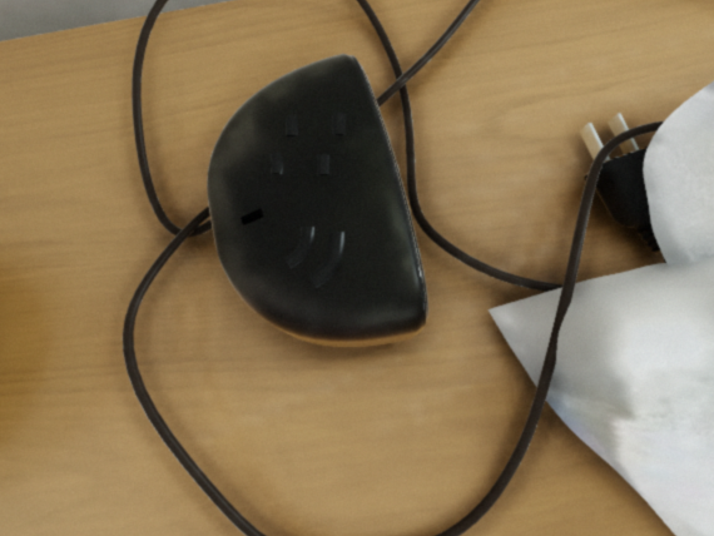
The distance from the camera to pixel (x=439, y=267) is 0.19 meters.
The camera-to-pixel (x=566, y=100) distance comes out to 0.21 meters.
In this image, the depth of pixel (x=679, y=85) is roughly 0.21 meters.
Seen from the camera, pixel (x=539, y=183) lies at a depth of 0.20 meters.
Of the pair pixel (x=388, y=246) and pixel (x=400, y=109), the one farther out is pixel (x=400, y=109).
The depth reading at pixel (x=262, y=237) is 0.15 meters.
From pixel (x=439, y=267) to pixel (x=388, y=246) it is 0.05 meters.
